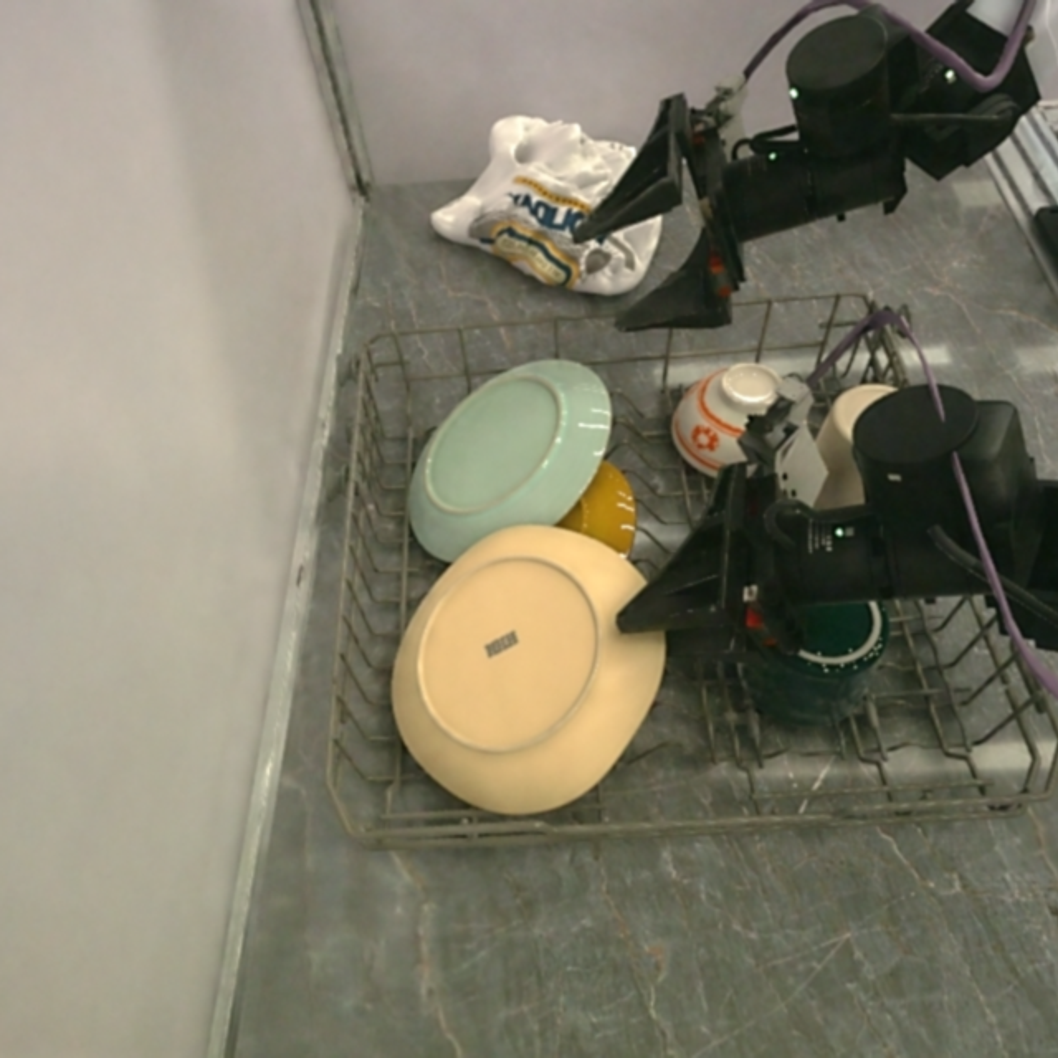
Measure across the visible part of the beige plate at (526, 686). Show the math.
Actual span ≈ 19.5 cm
Edge pixels: (448, 788), (608, 547)
Span in pixels = √((608 − 448)² + (788 − 547)²) = 289 px
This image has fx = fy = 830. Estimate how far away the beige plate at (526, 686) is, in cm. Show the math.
Depth = focal length × actual span ÷ span in pixels = 830 × 19.5 ÷ 289 = 56.0 cm
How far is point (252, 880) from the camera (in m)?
0.587
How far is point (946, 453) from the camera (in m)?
0.381
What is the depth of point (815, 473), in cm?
54.4
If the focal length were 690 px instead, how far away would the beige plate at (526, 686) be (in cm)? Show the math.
Depth = focal length × actual span ÷ span in pixels = 690 × 19.5 ÷ 289 = 46.6 cm
